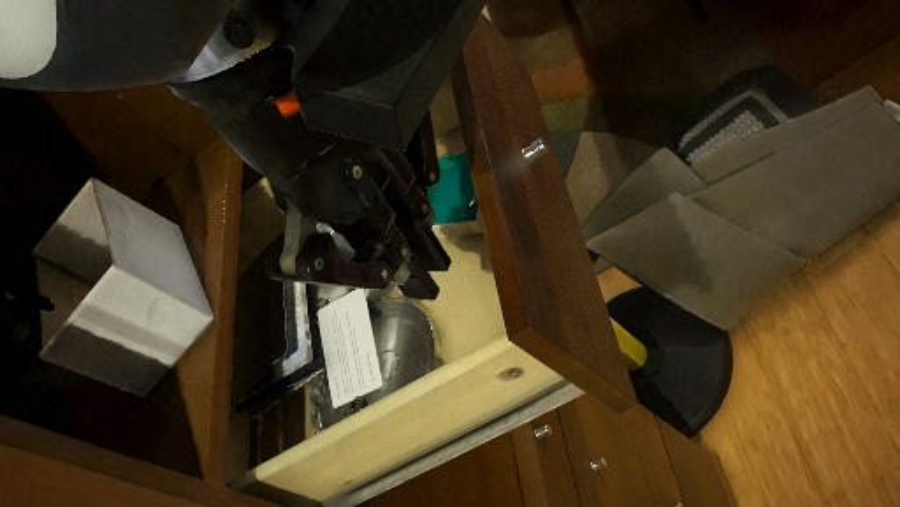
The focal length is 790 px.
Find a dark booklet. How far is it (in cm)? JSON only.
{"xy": [271, 393], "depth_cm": 64.6}
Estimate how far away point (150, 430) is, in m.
0.556
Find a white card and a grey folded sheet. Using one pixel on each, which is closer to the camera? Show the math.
White card: pixel (357, 363), depth: about 62.2 cm
Grey folded sheet: pixel (784, 171), depth: about 150.7 cm
Depths: 62.2 < 150.7
Closer to the camera: white card
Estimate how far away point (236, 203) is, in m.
0.658
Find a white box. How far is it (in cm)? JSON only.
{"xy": [153, 305], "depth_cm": 54.2}
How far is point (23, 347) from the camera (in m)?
0.754
